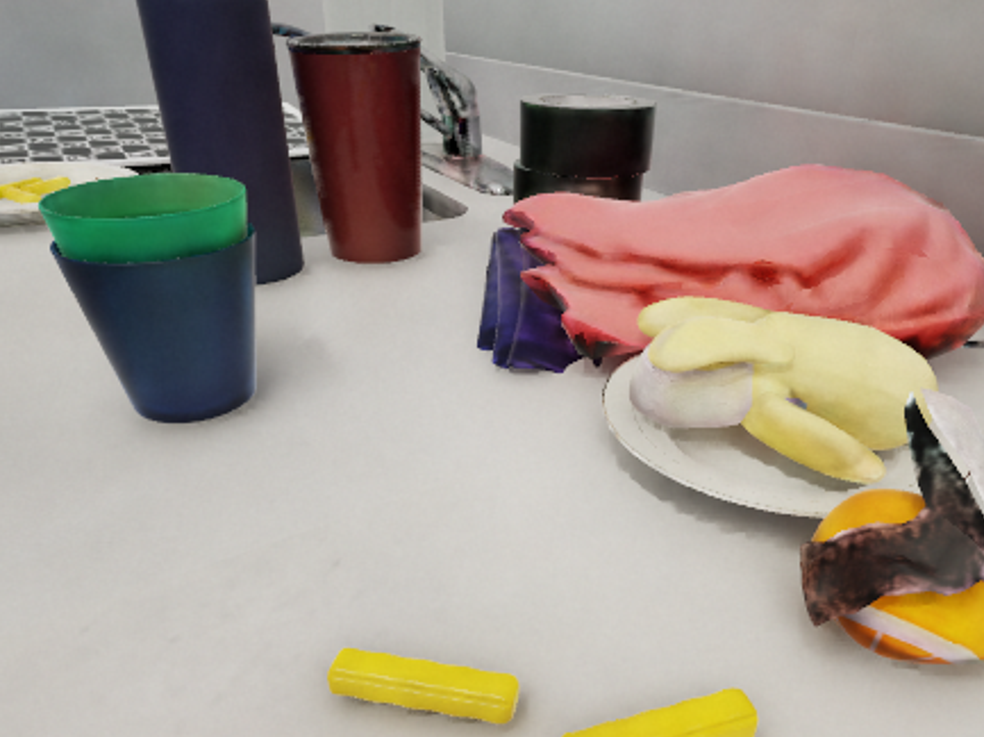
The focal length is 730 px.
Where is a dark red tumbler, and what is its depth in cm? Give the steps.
Location: (382, 133)
Edges: (353, 50), (357, 263)
Apparent span = sqrt((357 - 353)**2 + (263 - 50)**2) = 213 px
True span ~ 14.1 cm
Distance from the camera = focal length * true span / apparent span = 730 * 14.1 / 213 = 48.3 cm
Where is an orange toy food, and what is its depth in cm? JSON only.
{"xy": [891, 549], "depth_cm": 20.9}
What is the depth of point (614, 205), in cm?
51.6
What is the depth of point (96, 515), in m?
0.277
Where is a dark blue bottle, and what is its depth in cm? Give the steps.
Location: (210, 119)
Edges: (163, 125), (281, 102)
Apparent span = sqrt((281 - 163)**2 + (125 - 102)**2) = 120 px
True span ~ 7.1 cm
Distance from the camera = focal length * true span / apparent span = 730 * 7.1 / 120 = 43.2 cm
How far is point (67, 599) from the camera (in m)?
0.239
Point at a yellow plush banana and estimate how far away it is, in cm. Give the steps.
Location: (778, 371)
Edges: (765, 445), (798, 314)
Apparent span = sqrt((798 - 765)**2 + (445 - 314)**2) = 135 px
True span ~ 5.7 cm
Distance from the camera = focal length * true span / apparent span = 730 * 5.7 / 135 = 30.8 cm
